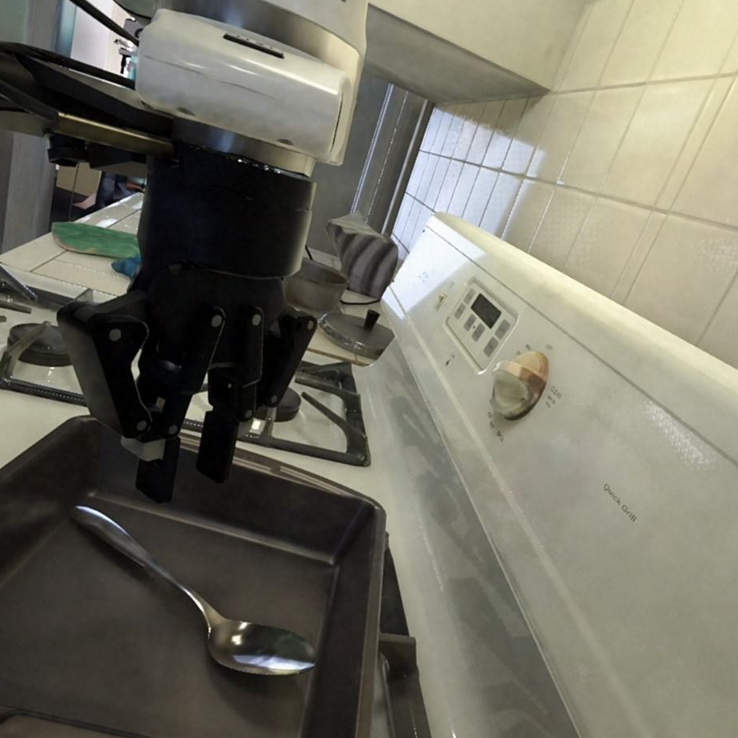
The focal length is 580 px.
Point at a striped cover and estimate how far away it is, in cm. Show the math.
Pixel: (373, 252)
Edge pixels: (341, 264), (396, 244)
Apparent span = sqrt((396 - 341)**2 + (264 - 244)**2) = 59 px
Actual span ~ 12.8 cm
Depth = focal length * actual span / apparent span = 580 * 12.8 / 59 = 125.8 cm
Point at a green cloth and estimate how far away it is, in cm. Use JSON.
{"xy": [95, 243], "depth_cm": 94.6}
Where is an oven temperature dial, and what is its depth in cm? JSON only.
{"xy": [530, 370], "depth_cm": 38.8}
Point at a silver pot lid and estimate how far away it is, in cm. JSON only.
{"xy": [337, 325], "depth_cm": 95.2}
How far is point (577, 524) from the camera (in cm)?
30.5
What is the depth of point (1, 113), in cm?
24.7
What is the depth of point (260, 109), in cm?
19.0
